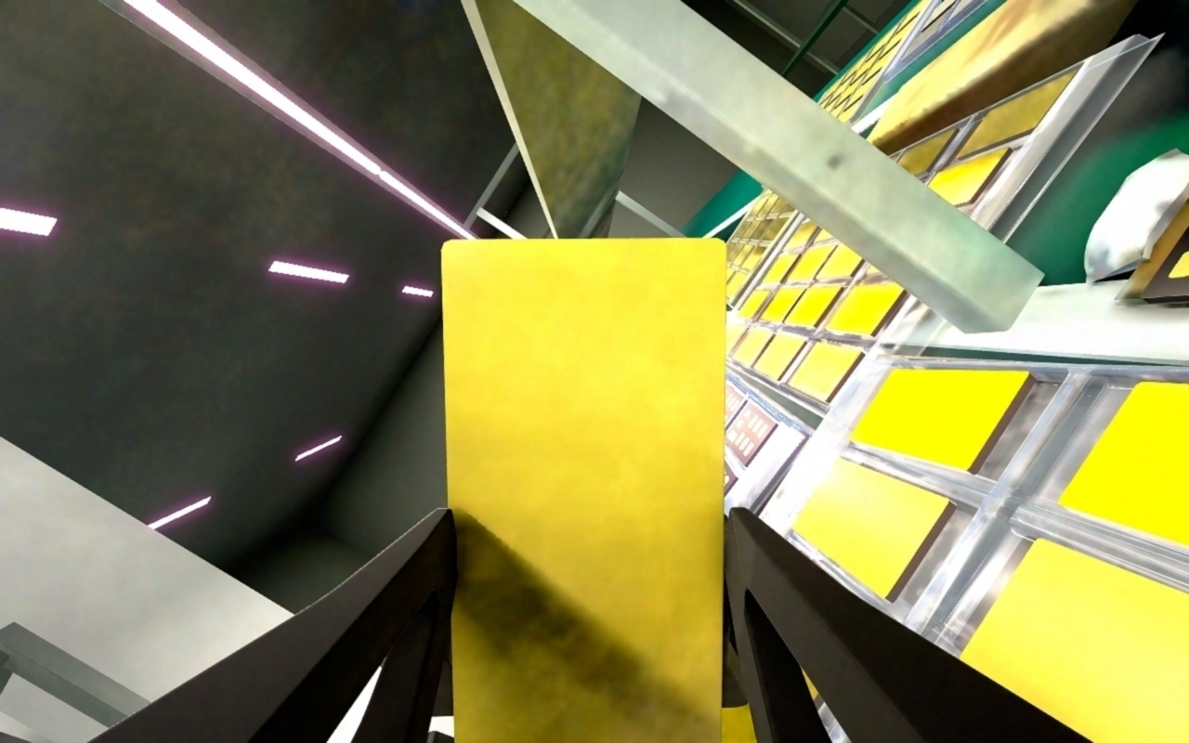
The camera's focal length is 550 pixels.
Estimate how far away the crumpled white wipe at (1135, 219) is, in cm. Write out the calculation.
Physical span: about 8.0 cm
Endpoints: (1097, 280), (1179, 151)
Apparent span = sqrt((1179 - 1097)^2 + (280 - 151)^2) = 153 px
Distance from the camera = focal length * physical span / apparent span = 550 * 8.0 / 153 = 28.8 cm
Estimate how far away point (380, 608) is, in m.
0.072
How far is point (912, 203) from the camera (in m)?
0.356
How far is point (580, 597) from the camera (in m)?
0.109
